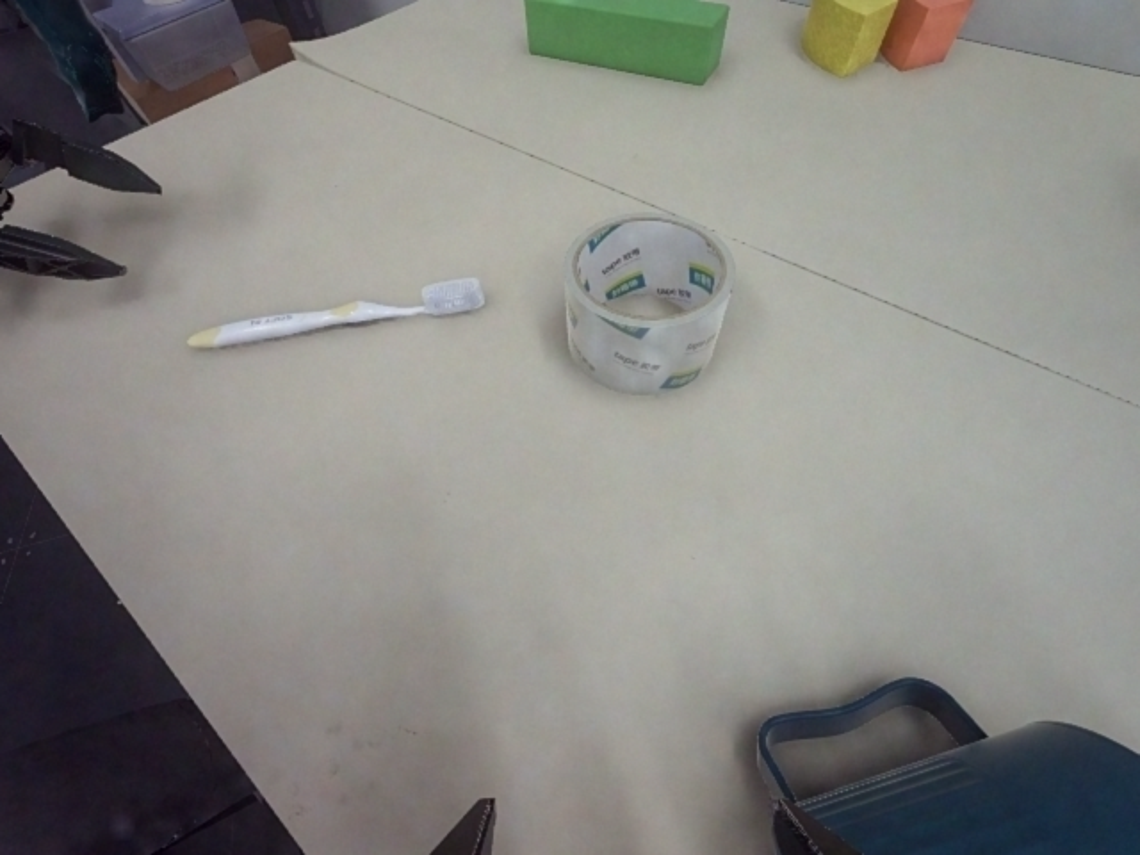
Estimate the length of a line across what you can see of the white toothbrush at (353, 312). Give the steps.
Physical size ≈ 18.8 cm
Opposite edges: (187, 340), (482, 291)
Size in the image = √((482 − 187)² + (340 − 291)²) = 299 px
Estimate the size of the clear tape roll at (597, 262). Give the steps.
Physical size ≈ 10.4 cm
Opposite edges: (650, 212), (650, 394)
Size in the image = 394 − 212 = 182 px
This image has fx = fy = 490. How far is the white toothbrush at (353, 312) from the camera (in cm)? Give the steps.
Depth = focal length × physical size / size in the image = 490 × 18.8 / 299 = 30.8 cm
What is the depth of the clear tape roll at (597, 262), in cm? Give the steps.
Depth = focal length × physical size / size in the image = 490 × 10.4 / 182 = 28.0 cm
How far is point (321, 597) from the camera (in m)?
0.228
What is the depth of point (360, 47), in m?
0.546
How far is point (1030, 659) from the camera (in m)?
0.203
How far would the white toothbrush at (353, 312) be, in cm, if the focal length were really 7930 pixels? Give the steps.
Depth = focal length × physical size / size in the image = 7930 × 18.8 / 299 = 498.6 cm
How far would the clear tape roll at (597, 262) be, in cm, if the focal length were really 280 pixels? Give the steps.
Depth = focal length × physical size / size in the image = 280 × 10.4 / 182 = 16.0 cm
